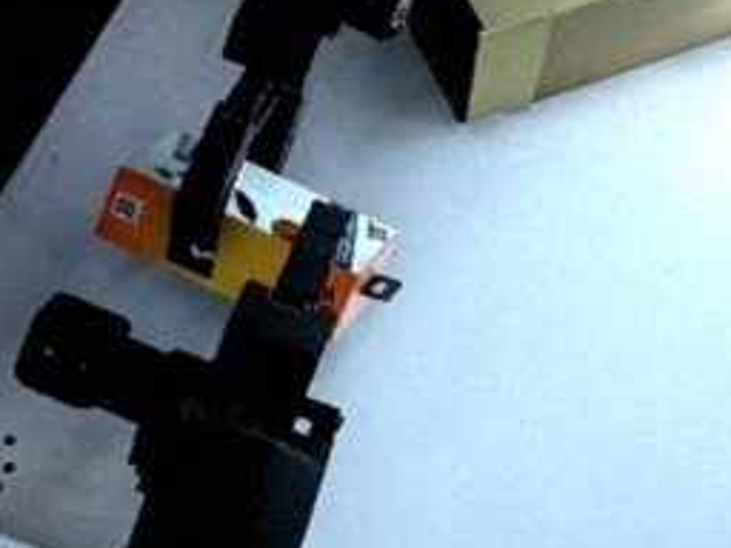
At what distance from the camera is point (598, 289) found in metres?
1.529

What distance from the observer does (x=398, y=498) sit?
1.442 metres

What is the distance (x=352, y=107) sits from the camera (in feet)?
5.185

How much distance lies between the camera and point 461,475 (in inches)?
57.22

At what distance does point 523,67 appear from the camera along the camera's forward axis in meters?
1.544

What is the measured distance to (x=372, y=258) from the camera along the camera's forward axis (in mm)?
1425

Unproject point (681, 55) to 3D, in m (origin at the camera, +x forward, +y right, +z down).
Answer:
(1.631, 0.228, -0.158)

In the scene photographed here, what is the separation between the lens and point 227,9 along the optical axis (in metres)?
1.609

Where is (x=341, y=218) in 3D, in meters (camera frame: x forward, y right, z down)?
(1.348, -0.014, -0.033)

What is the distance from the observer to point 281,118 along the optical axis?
1484 millimetres

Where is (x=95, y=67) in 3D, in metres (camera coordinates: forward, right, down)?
(1.575, -0.184, -0.142)

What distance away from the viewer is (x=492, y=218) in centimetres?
154.8
